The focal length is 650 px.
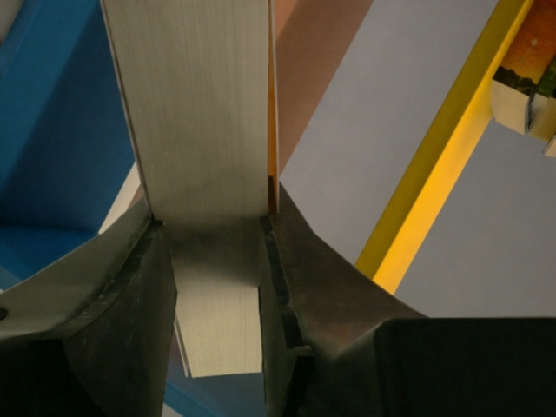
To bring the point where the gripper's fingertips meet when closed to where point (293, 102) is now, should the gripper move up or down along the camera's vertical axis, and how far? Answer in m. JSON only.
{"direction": "up", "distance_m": 0.074}

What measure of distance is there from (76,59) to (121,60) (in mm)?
410

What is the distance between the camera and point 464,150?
0.449 m

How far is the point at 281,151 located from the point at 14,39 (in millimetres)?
220

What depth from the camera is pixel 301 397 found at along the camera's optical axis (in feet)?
0.246

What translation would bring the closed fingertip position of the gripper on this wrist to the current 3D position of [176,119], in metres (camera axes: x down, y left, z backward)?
(-0.004, 0.001, 0.047)

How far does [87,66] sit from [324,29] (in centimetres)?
17.8

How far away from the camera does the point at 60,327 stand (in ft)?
0.225

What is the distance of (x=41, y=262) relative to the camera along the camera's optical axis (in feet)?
1.463

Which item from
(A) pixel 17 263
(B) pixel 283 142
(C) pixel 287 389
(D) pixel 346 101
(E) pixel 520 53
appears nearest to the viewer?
(C) pixel 287 389

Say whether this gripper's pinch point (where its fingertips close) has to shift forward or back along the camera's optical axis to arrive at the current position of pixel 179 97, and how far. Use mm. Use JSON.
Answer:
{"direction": "back", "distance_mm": 51}

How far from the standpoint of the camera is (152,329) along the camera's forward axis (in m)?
0.113

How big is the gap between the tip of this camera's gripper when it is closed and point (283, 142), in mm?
391

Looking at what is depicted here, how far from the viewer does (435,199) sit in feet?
1.435

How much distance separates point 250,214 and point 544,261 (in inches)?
26.64

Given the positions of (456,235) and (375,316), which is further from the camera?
(456,235)

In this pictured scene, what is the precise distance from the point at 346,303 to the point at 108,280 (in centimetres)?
3.3

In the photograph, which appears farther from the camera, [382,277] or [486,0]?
[486,0]

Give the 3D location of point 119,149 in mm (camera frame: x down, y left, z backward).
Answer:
(-52, 140, -573)

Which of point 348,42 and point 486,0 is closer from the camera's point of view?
point 348,42

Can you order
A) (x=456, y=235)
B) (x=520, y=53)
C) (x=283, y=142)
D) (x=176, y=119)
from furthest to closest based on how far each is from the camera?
1. (x=456, y=235)
2. (x=283, y=142)
3. (x=520, y=53)
4. (x=176, y=119)

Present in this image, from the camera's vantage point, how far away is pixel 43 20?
1.377 feet

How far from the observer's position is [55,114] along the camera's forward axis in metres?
0.474

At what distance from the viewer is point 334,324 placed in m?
0.071

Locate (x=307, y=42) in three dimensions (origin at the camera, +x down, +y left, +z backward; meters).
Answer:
(-0.120, -0.021, -0.468)

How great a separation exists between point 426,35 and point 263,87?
737 millimetres

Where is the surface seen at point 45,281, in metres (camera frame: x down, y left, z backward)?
(0.010, 0.031, -0.088)
